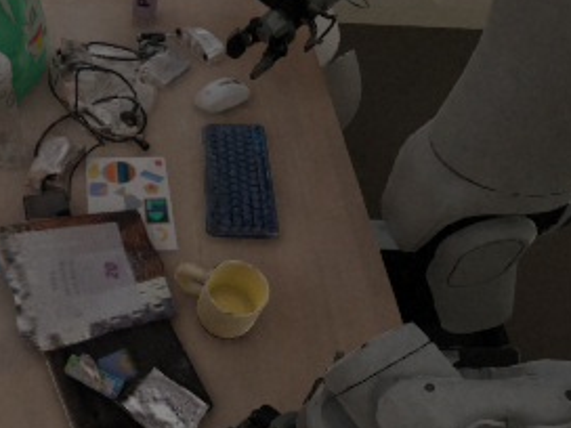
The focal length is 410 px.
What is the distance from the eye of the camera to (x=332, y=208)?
865mm

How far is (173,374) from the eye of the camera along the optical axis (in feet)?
1.787

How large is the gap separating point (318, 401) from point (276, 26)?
0.782 meters

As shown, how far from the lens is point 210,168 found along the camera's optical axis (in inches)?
32.27

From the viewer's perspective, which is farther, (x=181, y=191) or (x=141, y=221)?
(x=181, y=191)

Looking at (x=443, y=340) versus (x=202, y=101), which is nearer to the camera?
(x=202, y=101)

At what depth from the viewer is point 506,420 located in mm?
253

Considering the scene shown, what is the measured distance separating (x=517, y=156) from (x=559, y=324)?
4.888 feet

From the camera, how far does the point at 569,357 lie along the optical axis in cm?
184.1

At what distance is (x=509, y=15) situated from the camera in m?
0.655

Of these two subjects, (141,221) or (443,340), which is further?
(443,340)

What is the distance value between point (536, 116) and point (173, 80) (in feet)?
2.124

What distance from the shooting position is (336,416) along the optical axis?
0.351m

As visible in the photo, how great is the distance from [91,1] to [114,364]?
0.985m

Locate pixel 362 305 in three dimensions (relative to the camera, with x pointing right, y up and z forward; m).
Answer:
(0.105, -0.160, 0.747)

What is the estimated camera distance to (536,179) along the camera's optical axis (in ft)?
2.369

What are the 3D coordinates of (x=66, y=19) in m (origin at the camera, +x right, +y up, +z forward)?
(-0.560, 0.485, 0.997)

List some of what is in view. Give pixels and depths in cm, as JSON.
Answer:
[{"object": "clear plastic bag", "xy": [72, 57], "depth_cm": 86.6}, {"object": "flat printed booklet", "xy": [40, 263], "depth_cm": 54.3}, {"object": "colourful sticker sheet", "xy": [137, 185], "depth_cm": 74.7}]
